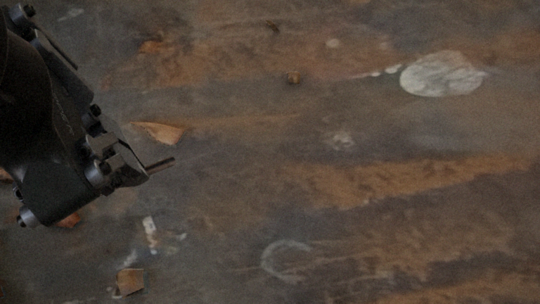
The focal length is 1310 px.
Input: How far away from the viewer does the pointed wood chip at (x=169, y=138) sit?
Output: It's roughly 70.2 centimetres from the lens.
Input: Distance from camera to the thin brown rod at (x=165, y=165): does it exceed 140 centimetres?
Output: nope
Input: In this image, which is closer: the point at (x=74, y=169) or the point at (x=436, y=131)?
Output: The point at (x=74, y=169) is in front.
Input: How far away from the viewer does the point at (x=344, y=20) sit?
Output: Close to 77.3 centimetres.
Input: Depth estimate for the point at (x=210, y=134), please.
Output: It's about 70.7 centimetres away.
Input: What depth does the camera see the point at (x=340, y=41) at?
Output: 75.9 centimetres from the camera.
